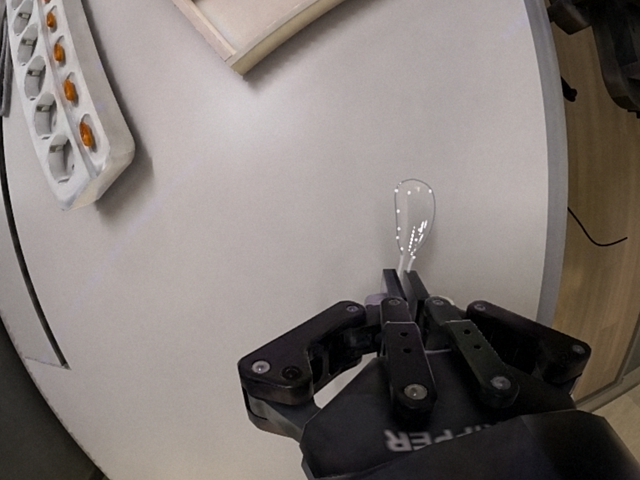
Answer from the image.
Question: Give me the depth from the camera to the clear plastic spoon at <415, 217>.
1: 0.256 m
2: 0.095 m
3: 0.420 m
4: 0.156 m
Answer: 4

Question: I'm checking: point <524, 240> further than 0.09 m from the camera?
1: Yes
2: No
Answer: 1

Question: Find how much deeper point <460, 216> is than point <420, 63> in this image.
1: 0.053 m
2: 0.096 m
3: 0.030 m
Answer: 3

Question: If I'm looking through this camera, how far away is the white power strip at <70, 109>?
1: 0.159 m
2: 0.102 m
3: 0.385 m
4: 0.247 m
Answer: 1

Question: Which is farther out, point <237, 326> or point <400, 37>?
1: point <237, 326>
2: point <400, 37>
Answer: 1

